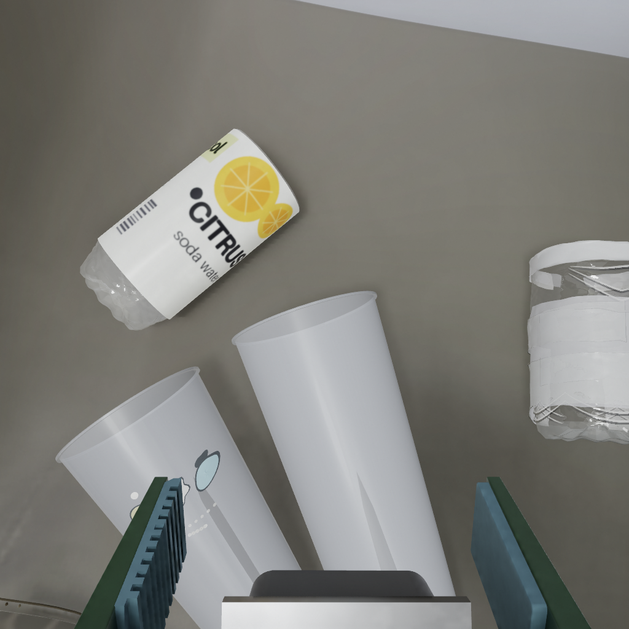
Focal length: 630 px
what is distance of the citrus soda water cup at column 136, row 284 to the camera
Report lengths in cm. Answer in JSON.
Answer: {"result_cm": 32.9}
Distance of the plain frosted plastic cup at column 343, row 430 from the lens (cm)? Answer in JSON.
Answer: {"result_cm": 29.1}
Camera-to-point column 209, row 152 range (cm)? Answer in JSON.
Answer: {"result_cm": 34.7}
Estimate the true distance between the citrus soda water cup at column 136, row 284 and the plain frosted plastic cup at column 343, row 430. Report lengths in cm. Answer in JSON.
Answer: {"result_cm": 13.4}
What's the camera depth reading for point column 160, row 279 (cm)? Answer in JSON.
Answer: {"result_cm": 33.3}
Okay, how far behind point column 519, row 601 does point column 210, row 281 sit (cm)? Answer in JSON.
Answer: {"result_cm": 22.2}
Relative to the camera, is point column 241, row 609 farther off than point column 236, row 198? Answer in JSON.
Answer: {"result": false}
